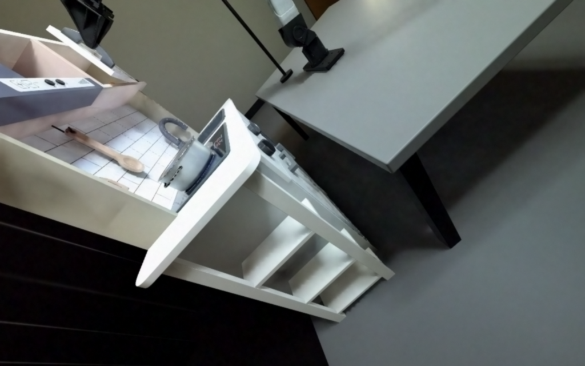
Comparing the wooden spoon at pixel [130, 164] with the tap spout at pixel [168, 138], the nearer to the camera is the wooden spoon.
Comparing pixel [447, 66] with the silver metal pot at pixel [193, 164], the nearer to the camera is pixel [447, 66].
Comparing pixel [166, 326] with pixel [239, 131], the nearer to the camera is pixel [239, 131].
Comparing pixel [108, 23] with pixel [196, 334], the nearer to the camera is pixel [108, 23].
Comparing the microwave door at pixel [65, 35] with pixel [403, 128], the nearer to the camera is pixel [403, 128].
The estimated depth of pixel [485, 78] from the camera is 24.3 centimetres.
